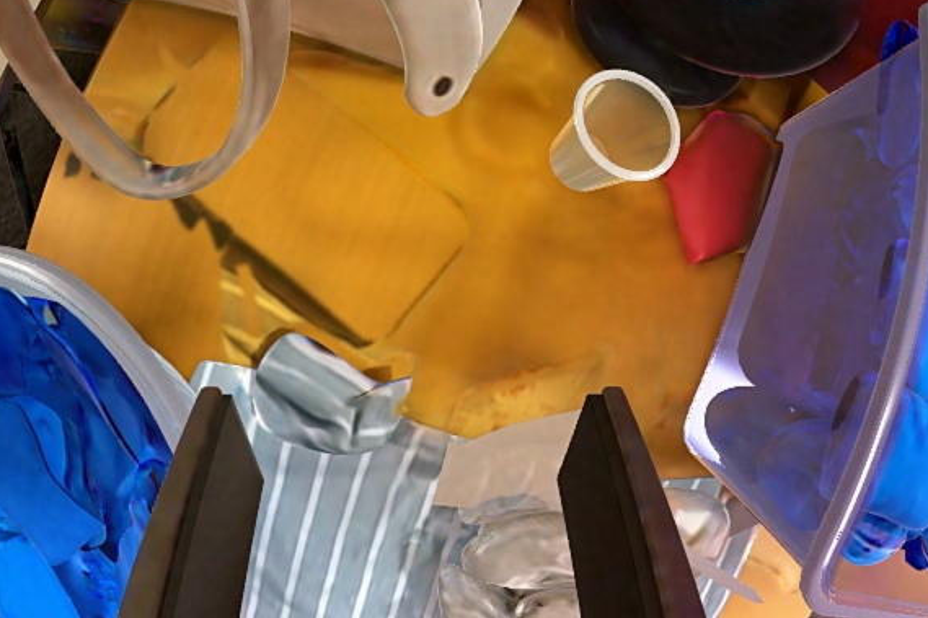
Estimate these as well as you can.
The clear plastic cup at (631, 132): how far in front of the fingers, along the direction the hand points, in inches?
6.8
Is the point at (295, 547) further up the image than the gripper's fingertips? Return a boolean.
False
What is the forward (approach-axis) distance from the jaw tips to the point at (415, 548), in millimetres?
60
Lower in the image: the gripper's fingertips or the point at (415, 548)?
The point at (415, 548)
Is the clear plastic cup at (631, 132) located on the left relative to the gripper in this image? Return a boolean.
False
